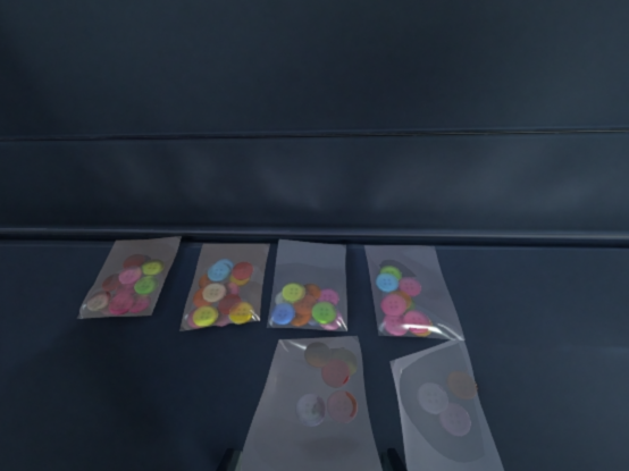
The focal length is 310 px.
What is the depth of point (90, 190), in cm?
22.6
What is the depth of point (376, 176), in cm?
20.5
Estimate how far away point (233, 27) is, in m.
0.147
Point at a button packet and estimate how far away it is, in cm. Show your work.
Position in the image: (226, 292)
Edge pixels: (193, 283), (262, 292)
Apparent span = sqrt((262 - 193)^2 + (292 - 283)^2) = 70 px
Real span ≈ 4.7 cm
Distance from the camera = focal length * real span / apparent span = 310 * 4.7 / 70 = 20.8 cm
